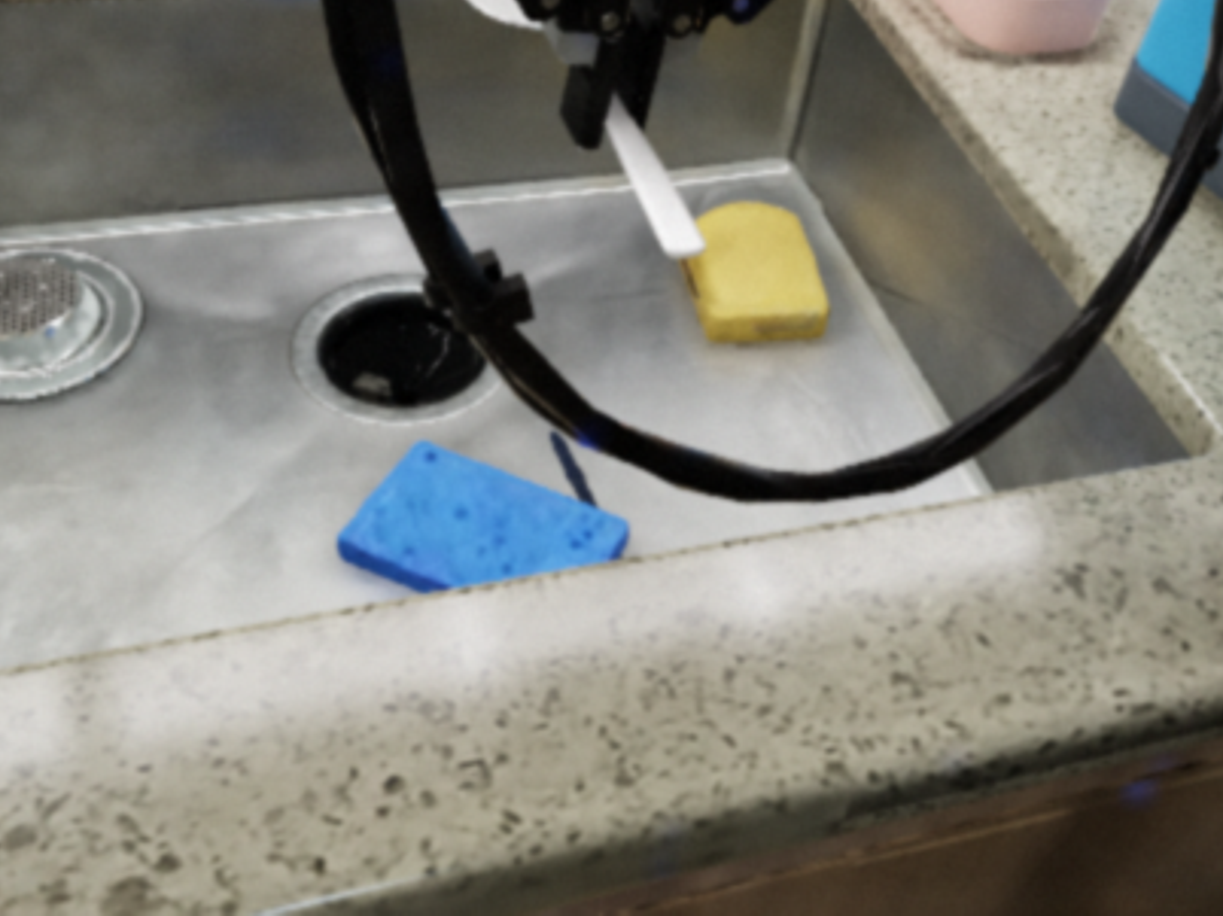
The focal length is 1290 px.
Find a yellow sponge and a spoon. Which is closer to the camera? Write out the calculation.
Yellow sponge: at (768, 244), depth ~ 73.6 cm
Spoon: at (628, 147), depth ~ 36.9 cm
Compare the depths: 36.9 < 73.6
Closer: spoon
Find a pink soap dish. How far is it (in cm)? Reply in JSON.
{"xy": [1020, 34], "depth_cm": 63.4}
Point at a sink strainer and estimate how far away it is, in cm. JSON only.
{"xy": [44, 293], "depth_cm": 64.2}
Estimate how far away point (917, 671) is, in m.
0.376
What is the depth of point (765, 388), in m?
0.684
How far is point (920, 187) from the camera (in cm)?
66.4
